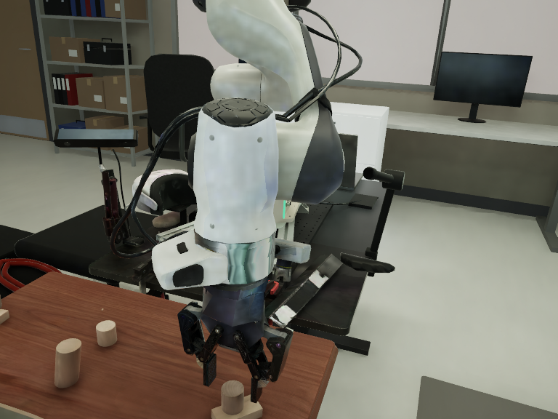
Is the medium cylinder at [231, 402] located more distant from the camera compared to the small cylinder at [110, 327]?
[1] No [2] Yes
1

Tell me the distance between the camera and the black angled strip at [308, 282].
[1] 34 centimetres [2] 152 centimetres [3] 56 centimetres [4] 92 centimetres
4

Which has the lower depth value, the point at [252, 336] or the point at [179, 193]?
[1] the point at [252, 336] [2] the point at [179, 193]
1

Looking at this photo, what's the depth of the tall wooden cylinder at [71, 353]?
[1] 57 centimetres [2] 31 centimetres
1

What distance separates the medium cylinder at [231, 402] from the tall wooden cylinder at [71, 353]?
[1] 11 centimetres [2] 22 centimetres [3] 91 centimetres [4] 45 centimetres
2

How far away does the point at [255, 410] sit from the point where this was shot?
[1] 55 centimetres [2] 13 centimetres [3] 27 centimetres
1

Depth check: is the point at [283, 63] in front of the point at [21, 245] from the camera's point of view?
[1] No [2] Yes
2

